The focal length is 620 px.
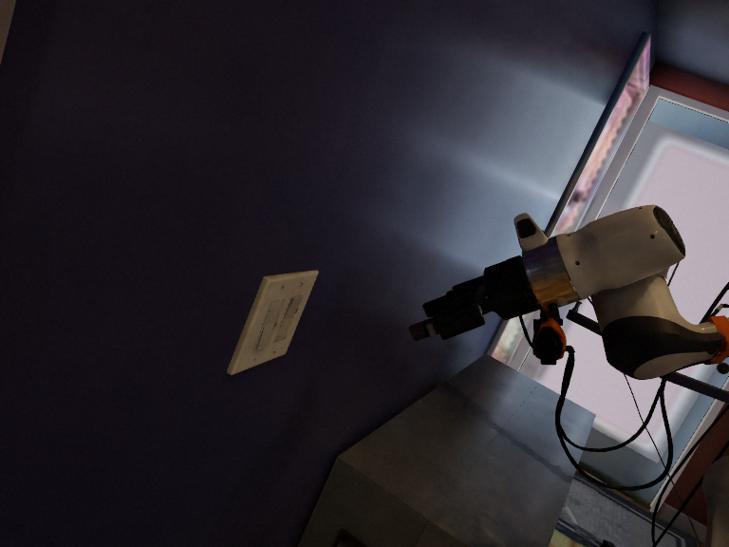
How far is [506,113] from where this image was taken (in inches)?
48.76

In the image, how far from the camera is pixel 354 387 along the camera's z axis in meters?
1.206

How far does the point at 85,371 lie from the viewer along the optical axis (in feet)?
1.661

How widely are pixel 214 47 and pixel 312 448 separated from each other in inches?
33.36

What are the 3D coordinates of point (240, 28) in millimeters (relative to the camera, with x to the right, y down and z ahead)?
(-95, -187, 478)

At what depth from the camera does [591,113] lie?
86.71 inches

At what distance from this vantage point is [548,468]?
1.646 metres

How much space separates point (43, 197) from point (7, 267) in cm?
5.0

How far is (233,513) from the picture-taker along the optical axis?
952 mm

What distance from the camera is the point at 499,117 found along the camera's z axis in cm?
121.0

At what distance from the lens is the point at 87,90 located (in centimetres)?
38.6

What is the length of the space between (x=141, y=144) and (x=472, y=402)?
1.575 meters

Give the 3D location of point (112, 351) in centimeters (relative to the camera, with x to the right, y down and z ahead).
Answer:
(-21.2, 6.6, 52.4)

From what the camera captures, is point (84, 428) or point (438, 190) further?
point (438, 190)

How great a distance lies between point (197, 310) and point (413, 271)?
2.079 feet

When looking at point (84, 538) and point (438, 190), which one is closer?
point (84, 538)

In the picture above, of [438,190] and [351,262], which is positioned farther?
[438,190]
